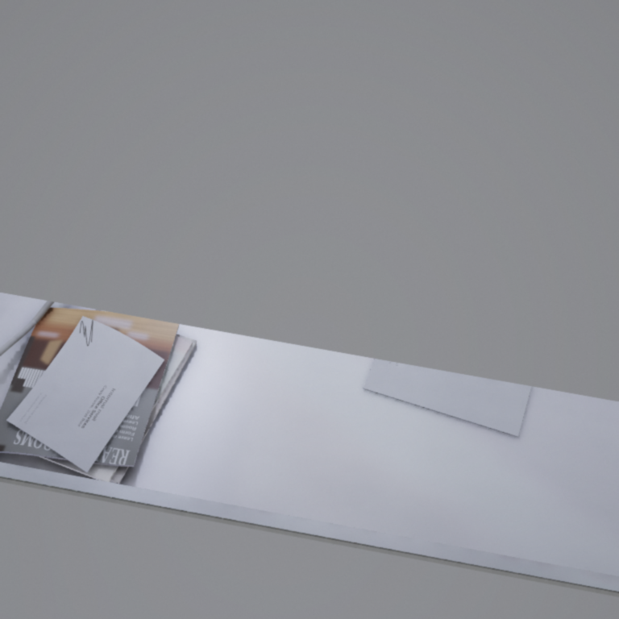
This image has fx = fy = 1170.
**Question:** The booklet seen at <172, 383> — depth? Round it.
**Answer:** ~1.7 metres

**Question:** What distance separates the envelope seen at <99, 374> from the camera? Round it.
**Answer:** ~1.7 metres

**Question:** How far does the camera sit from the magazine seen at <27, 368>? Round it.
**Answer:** ~1.7 metres

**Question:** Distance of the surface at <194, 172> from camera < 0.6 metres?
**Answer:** no

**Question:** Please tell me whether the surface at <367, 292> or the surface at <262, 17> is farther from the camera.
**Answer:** the surface at <367, 292>

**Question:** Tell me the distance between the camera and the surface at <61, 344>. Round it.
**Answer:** ~1.7 metres

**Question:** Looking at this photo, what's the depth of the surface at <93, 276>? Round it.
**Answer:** ~1.1 metres

